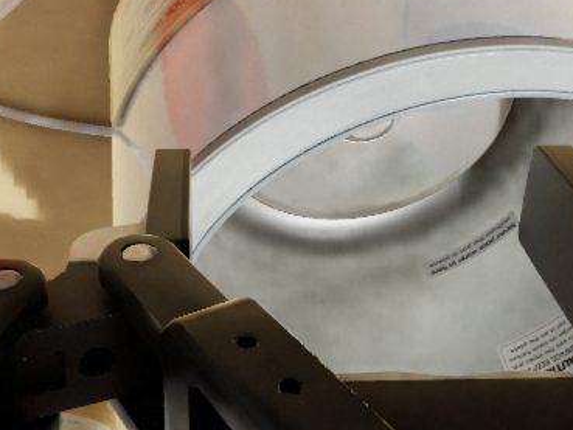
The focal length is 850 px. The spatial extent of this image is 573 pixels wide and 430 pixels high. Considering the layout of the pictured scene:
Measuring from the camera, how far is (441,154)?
497 mm

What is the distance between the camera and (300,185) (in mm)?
496

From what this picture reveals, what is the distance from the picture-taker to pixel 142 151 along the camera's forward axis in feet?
1.071

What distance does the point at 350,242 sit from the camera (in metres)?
0.540

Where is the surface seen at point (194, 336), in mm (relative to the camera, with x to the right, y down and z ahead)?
(-11, 14, 96)

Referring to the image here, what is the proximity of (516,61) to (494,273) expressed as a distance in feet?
0.785

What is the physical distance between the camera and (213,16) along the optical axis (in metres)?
0.327

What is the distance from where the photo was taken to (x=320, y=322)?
495mm

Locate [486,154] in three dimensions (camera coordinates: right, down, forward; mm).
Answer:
(118, -36, 520)

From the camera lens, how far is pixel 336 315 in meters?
0.501

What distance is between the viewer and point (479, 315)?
48.8 centimetres

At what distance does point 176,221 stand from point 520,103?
39.8cm

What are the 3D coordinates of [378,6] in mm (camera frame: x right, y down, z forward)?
(30, -70, 289)

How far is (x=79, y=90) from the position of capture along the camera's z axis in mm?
502

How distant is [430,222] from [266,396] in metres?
0.459
